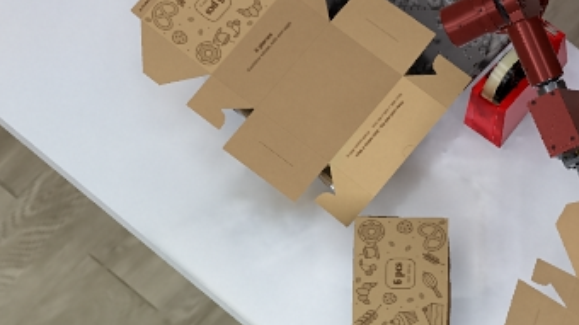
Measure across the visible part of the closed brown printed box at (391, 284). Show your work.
Real size ~ 12.8 cm
Edges: (352, 284), (450, 286)
Size in the image = sqrt((450 - 352)**2 + (286 - 284)**2) = 98 px
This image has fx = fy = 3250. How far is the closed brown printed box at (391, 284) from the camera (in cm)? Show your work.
Distance from the camera = focal length * real size / size in the image = 3250 * 12.8 / 98 = 424.5 cm
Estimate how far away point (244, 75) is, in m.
4.347
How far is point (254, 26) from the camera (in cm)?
436.7
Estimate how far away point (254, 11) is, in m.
4.373
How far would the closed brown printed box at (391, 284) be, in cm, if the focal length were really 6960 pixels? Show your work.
Distance from the camera = focal length * real size / size in the image = 6960 * 12.8 / 98 = 909.1 cm
